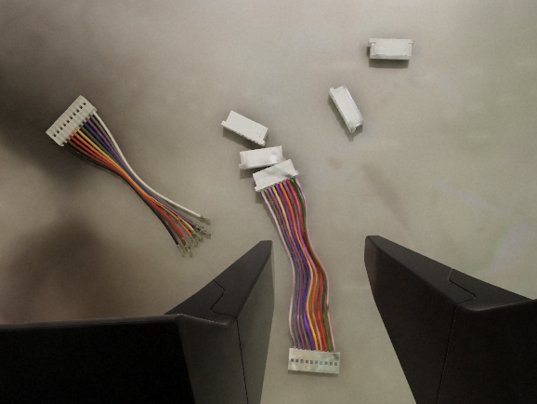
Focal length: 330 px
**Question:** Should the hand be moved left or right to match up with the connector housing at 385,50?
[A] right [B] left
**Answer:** A

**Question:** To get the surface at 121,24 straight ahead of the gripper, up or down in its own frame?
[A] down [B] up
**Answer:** B

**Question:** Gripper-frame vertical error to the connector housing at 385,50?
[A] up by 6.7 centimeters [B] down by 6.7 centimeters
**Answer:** A

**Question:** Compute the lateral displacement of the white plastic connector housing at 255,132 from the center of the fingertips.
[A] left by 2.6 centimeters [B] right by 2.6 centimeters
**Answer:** A

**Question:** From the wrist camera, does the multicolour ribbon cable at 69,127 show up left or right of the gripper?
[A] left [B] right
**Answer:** A

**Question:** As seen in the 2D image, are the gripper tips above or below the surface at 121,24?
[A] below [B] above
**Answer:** A

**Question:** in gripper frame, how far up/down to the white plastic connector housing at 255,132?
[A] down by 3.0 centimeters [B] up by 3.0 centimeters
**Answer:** B

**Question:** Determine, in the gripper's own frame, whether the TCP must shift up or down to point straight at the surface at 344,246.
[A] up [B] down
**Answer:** B

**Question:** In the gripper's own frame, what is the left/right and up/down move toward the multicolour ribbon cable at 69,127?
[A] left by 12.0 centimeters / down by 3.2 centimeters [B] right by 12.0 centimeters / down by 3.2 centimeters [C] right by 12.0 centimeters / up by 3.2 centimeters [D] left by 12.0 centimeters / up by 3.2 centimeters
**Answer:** D

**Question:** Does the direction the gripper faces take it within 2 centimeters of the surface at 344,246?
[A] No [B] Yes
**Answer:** A

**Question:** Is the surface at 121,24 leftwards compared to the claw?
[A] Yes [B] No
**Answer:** A

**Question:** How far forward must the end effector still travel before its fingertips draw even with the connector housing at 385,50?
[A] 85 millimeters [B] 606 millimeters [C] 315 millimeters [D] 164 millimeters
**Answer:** A

